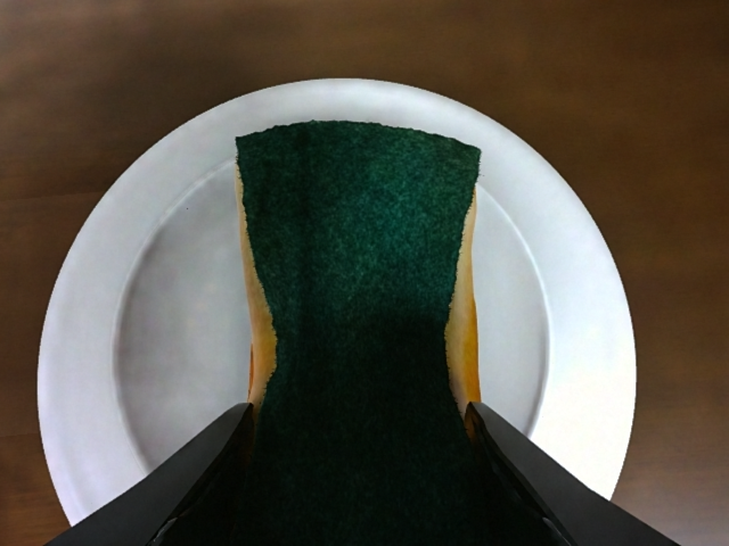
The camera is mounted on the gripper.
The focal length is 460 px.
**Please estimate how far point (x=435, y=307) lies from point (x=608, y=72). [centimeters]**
16.8

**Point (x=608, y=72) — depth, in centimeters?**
20.0

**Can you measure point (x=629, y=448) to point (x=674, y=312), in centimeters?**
5.2

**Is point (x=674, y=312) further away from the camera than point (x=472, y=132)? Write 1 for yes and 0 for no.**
1

